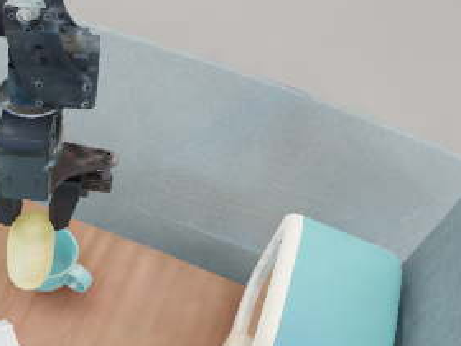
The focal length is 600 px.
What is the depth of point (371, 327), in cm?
42.1
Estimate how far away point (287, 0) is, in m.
0.878
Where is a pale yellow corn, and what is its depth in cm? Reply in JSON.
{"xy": [32, 257], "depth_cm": 38.8}
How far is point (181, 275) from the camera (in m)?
0.596
